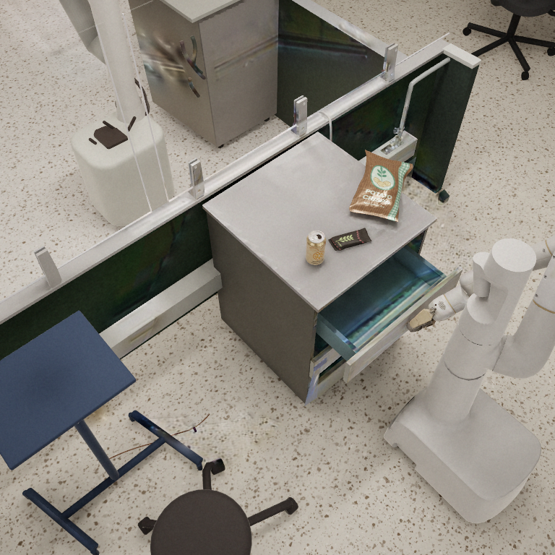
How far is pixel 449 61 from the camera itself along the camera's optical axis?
9.290 feet

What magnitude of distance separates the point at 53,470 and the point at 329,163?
169.6cm

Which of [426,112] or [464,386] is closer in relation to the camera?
[464,386]

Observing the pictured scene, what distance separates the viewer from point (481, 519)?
2.34 metres

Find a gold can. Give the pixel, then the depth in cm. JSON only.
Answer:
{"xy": [317, 255], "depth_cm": 205.8}

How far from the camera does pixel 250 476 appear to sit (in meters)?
2.52

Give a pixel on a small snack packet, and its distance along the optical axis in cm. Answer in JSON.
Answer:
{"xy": [346, 239], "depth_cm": 215.5}

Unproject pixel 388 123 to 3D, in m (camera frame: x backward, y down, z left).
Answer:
(-2.917, -0.737, -0.530)

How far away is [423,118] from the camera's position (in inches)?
123.53

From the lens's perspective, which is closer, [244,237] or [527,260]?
[527,260]

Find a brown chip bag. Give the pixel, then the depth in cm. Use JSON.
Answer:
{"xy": [374, 186], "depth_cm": 223.4}

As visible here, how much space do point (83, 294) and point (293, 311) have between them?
0.75 meters

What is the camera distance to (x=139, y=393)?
2.74m

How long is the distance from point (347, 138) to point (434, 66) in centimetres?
52.3

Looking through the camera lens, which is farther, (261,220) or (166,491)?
(166,491)

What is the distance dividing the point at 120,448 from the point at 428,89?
7.213 feet

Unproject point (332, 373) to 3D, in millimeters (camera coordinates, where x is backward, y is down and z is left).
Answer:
(-2550, 403, -228)

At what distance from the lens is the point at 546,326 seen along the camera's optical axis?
184.9 cm

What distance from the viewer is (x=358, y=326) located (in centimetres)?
226.1

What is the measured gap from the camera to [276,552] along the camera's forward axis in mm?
2353
